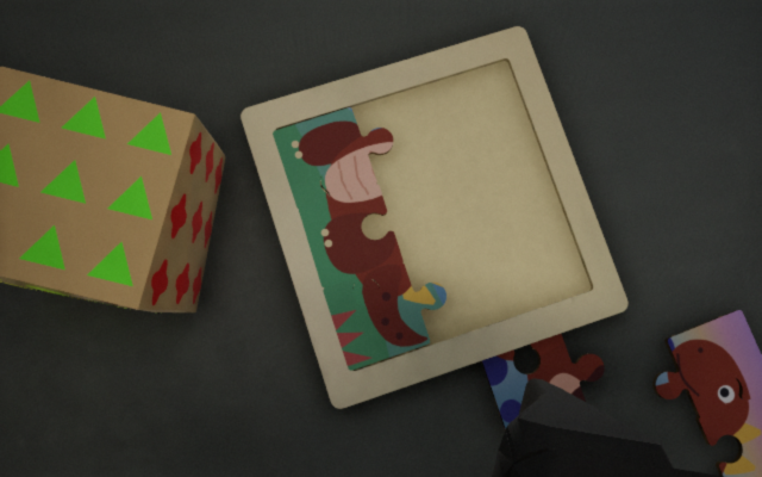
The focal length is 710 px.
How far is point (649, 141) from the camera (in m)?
0.265
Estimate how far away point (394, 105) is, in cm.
25.9
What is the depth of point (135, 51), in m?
0.260
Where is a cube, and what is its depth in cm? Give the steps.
Pixel: (87, 214)
Opposite edges: (76, 296), (117, 95)
Span in the image = sqrt((117 - 76)^2 + (296 - 95)^2) = 205 px
Actual span ≈ 5.7 cm
Depth = focal length * actual span / span in the image = 710 * 5.7 / 205 = 19.7 cm
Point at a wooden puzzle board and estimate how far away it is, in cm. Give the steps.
Pixel: (517, 260)
Opposite edges: (384, 67), (482, 360)
Span in the image = sqrt((482 - 384)^2 + (360 - 67)^2) = 309 px
Actual span ≈ 11.0 cm
Depth = focal length * actual span / span in the image = 710 * 11.0 / 309 = 25.3 cm
